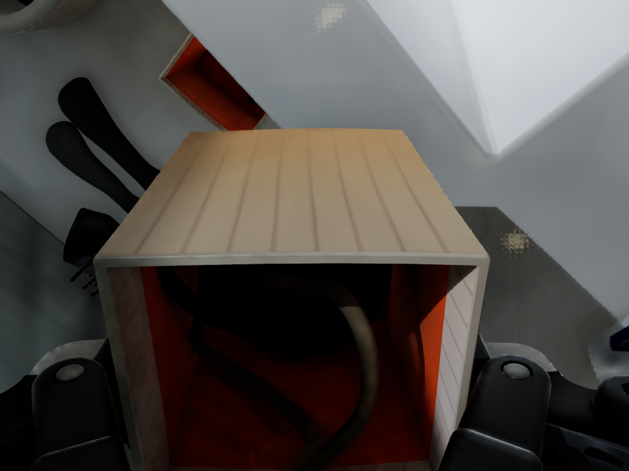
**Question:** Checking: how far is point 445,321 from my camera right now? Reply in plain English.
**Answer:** 10.8 cm from the camera.

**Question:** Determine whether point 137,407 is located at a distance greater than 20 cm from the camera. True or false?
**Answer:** False

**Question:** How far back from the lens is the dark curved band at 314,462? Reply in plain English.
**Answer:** Maybe 11.8 cm.

